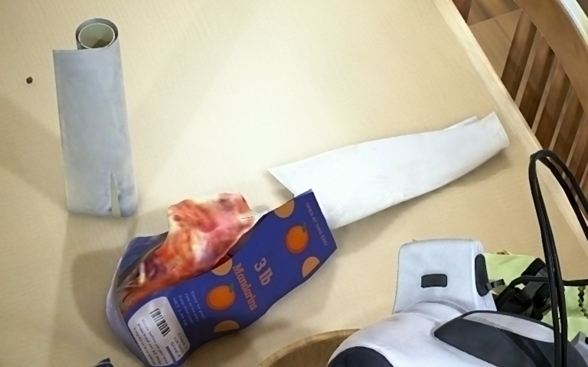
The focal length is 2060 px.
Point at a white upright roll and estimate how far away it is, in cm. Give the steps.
Position in the image: (82, 135)
Endpoints: (59, 122), (127, 116)
Size in pixels = √((127 - 59)² + (122 - 116)²) = 68 px
Actual size ≈ 7.4 cm
Distance = focal length × actual size / size in pixels = 2060 × 7.4 / 68 = 224.2 cm
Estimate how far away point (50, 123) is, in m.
2.450
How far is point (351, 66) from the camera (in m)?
2.502
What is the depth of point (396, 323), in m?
1.470
